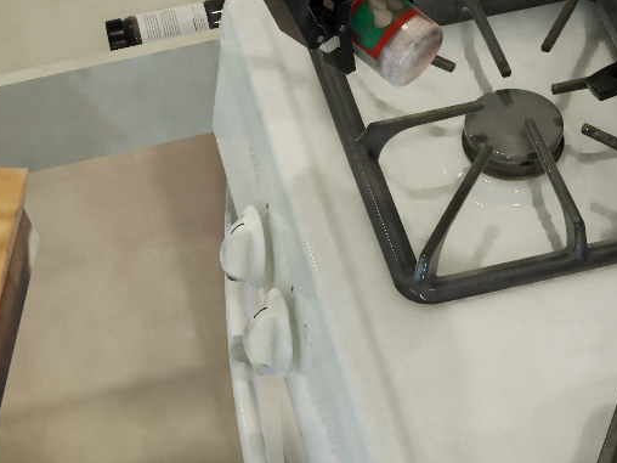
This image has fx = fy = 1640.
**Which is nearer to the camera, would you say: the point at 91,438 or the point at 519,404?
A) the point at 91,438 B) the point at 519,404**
B)

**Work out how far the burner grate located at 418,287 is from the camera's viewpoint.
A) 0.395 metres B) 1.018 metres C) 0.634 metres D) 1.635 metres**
B)

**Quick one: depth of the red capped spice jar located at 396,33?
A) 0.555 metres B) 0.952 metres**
B)

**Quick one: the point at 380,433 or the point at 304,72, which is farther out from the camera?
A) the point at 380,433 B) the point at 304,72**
B)

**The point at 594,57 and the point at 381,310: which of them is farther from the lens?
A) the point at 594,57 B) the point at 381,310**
A)

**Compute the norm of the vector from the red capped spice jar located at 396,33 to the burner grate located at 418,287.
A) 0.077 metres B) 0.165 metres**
B)

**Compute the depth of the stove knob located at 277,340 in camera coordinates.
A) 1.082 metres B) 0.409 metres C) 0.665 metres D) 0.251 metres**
A)

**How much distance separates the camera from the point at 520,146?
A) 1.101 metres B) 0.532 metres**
A)

